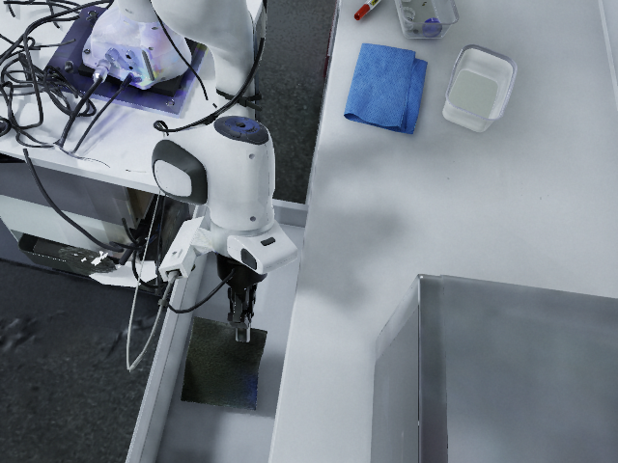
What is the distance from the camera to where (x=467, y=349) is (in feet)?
1.82

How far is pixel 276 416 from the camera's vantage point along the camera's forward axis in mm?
755

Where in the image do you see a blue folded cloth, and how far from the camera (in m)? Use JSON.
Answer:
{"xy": [388, 78], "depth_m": 1.061}

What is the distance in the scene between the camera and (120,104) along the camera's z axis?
1155 millimetres

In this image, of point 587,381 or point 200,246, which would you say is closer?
point 587,381

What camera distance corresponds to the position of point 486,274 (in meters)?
0.89

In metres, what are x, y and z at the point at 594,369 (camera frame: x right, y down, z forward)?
(0.288, 0.140, 0.558)

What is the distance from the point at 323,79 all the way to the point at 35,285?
1320 mm

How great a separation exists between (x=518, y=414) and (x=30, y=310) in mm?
1570

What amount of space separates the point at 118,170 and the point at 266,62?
134.1 cm

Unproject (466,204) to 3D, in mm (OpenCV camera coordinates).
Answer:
(271, -47, 950)

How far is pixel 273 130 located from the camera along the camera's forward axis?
211.0cm

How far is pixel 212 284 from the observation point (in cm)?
103.8

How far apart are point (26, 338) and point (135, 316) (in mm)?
317

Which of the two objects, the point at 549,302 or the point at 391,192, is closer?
the point at 549,302

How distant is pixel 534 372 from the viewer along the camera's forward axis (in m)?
0.55

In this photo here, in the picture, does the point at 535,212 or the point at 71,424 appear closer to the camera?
the point at 535,212

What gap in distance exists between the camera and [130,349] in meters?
1.67

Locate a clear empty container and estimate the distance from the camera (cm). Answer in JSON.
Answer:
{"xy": [482, 76], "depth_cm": 109.5}
